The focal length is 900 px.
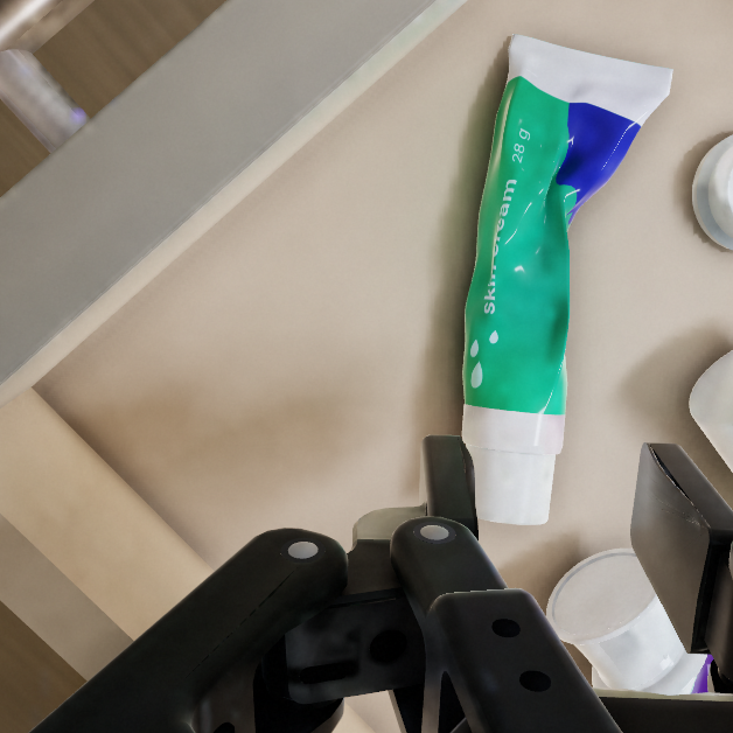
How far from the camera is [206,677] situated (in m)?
0.096

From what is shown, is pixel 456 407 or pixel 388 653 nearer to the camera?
pixel 388 653

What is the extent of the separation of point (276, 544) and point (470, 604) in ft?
0.104

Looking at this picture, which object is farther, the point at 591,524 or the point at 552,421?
the point at 591,524

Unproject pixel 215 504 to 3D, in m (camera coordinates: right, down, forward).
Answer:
(-0.038, 0.035, 0.226)

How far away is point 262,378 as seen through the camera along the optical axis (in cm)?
22.4

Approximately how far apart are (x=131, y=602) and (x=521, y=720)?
0.098 metres

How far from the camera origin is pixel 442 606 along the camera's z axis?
0.102m

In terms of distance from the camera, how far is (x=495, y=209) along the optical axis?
0.218 meters

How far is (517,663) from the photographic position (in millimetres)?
91

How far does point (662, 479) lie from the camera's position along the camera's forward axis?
153mm

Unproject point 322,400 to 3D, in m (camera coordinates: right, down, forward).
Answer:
(-0.011, 0.009, 0.228)

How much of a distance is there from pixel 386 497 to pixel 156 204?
0.132 metres

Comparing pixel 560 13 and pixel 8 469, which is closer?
pixel 8 469

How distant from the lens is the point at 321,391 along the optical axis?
8.95 inches

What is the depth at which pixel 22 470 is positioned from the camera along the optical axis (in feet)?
0.547

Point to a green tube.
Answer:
(578, 125)

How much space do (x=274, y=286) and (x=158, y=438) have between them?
0.047 m
